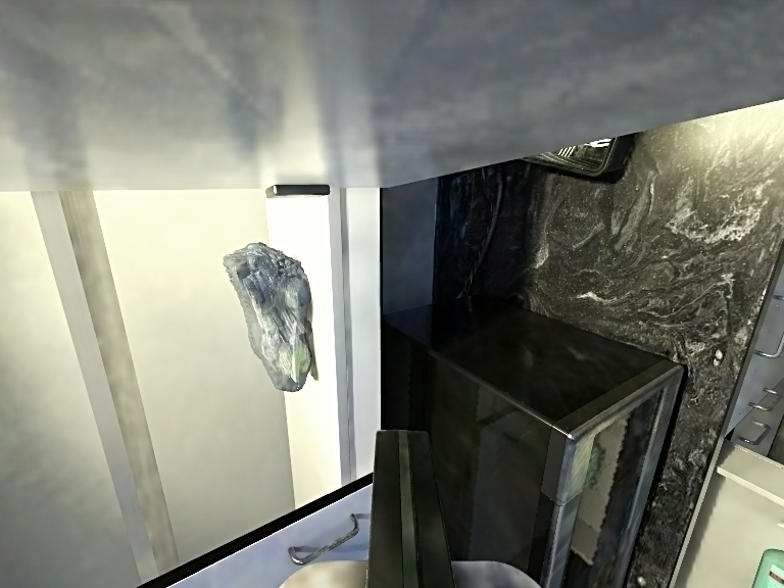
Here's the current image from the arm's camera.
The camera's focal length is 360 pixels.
please estimate depth for pixel x=127, y=78
Answer in a sentence.
It's roughly 10.1 centimetres from the lens.
can u tell if pixel x=572, y=61 is left or right of gripper
Tell me briefly.
Right, judging by the image.
Horizontal alignment with pixel x=262, y=63 requires moving which way, left or right? Tell me briefly.
left
Looking at the gripper, is pixel x=127, y=78 off to its left or its right? Tell me briefly.
Looks like left.
How far is pixel x=262, y=63 displaced vertically from the end effector's aim, in the end effector frame? Tell me briefly.
About 9.2 centimetres up.
According to the camera on the gripper, do we move up or down to point at pixel x=572, y=61? Answer in a sentence.
Move the hand up.
wrist cam: pixel x=127, y=78 above or below the jaws' center line, how far
Tell me briefly.
Just 8.9 centimetres up.
Report the distance pixel x=262, y=63 lies ahead of the fingertips along the gripper's heading. Tell me briefly.
4.4 centimetres more.
